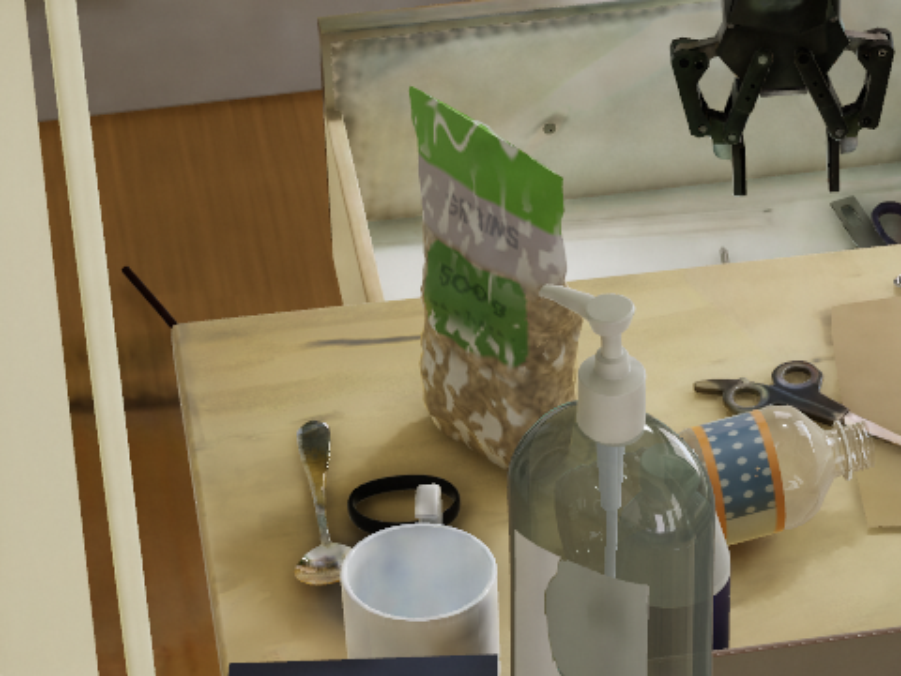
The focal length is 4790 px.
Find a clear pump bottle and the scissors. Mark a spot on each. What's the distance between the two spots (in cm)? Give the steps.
Clear pump bottle: at (595, 554), depth ≈ 214.5 cm
Scissors: at (823, 408), depth ≈ 273.1 cm
Offset across the image ≈ 14.1 cm
Depth offset = 273.1 - 214.5 = 58.6 cm
Distance = sqrt(offset across the image^2 + depth offset^2) = sqrt(14.1^2 + 58.6^2) = 60.3 cm
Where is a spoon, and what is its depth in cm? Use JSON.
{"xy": [318, 440], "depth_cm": 271.9}
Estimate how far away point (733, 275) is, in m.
2.845
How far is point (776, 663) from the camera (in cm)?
232.2
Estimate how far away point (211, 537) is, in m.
2.659
